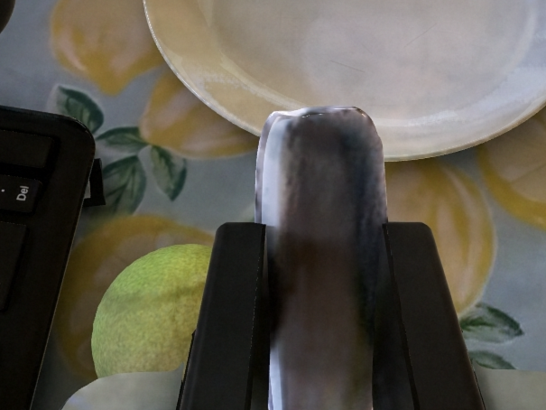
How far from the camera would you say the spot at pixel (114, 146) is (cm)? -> roughly 33.0 cm
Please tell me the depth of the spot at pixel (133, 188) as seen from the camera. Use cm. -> roughly 31.9 cm
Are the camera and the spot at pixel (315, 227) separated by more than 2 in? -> yep
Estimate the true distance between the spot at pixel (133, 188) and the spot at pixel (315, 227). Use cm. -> roughly 23.6 cm
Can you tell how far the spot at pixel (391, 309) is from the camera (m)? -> roughly 0.080 m
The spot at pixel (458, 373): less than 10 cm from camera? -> yep
